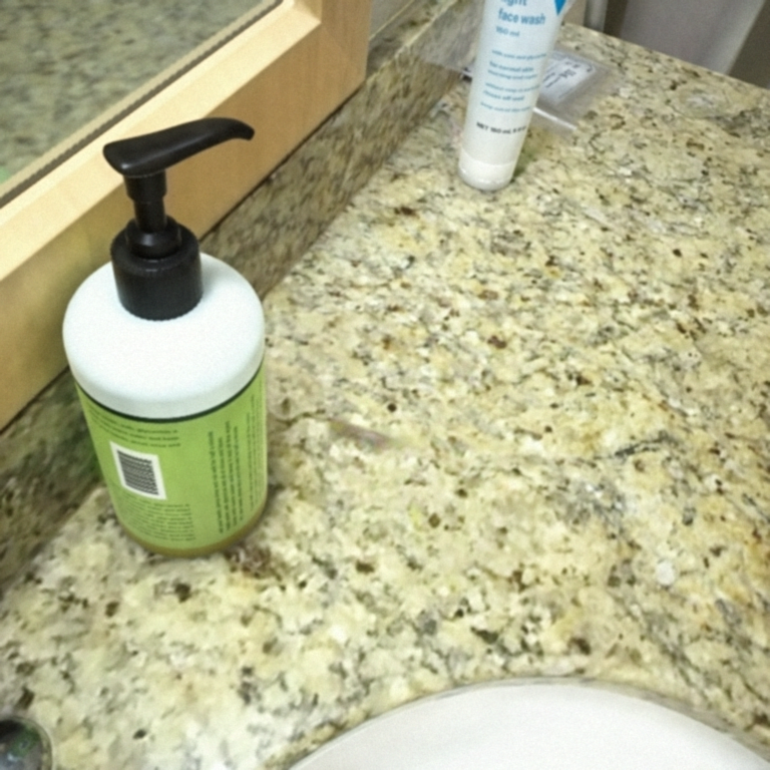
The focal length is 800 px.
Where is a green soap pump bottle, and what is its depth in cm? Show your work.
Location: (176, 398)
Endpoints: (85, 416), (265, 398)
Apparent span = sqrt((265 - 85)**2 + (416 - 398)**2) = 181 px
Actual span ~ 6.2 cm
Distance from the camera = focal length * actual span / apparent span = 800 * 6.2 / 181 = 27.4 cm
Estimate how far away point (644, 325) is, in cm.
45.9
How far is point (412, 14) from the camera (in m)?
0.497
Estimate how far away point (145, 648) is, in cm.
31.3
